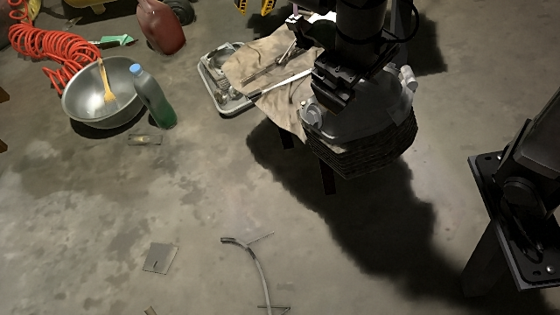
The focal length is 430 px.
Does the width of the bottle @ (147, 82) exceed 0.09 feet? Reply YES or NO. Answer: YES.
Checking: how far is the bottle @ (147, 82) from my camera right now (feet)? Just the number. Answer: 3.8
